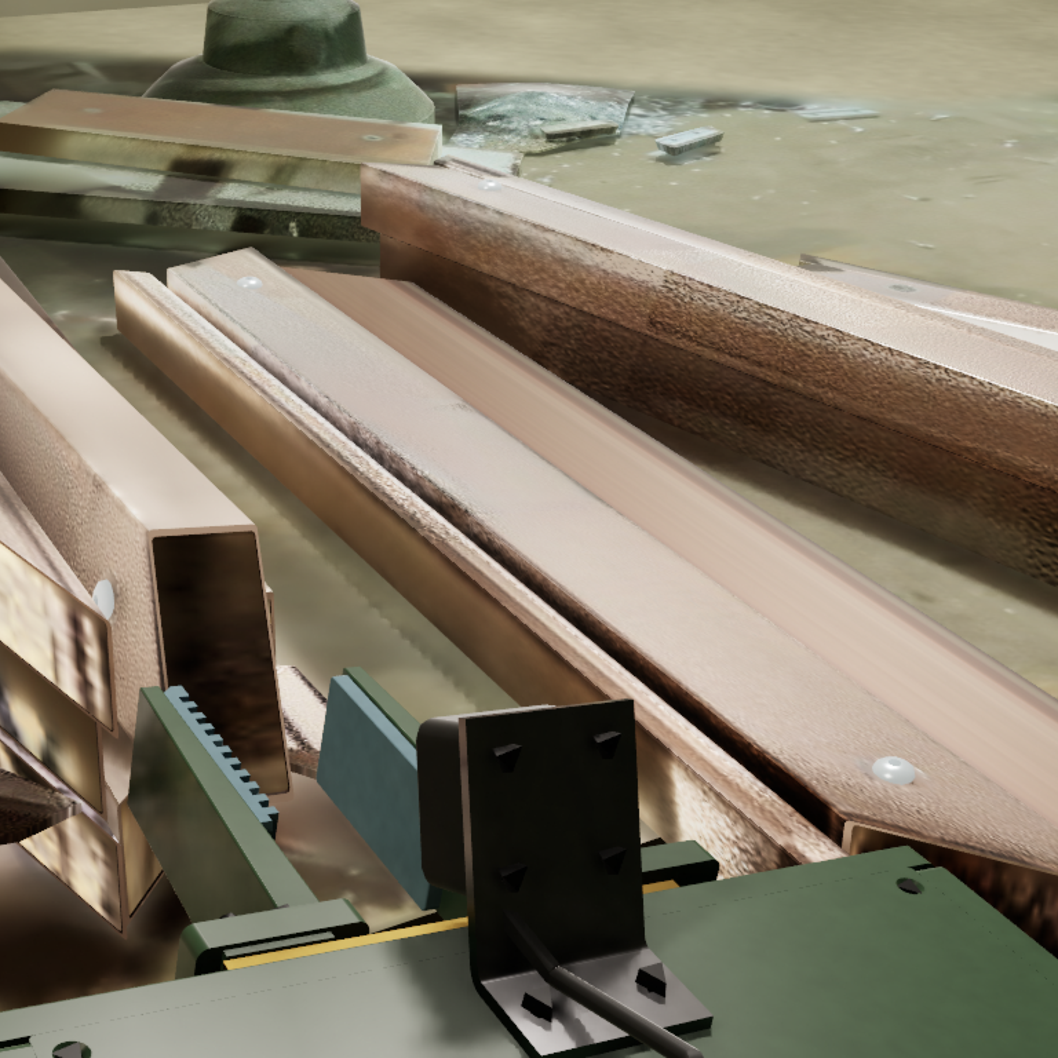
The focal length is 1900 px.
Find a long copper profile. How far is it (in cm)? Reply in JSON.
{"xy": [708, 345], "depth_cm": 56.9}
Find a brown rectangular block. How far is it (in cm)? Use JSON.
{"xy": [120, 135], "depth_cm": 76.2}
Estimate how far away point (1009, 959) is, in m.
0.282
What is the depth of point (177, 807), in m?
0.316
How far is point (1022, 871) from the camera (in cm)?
34.8
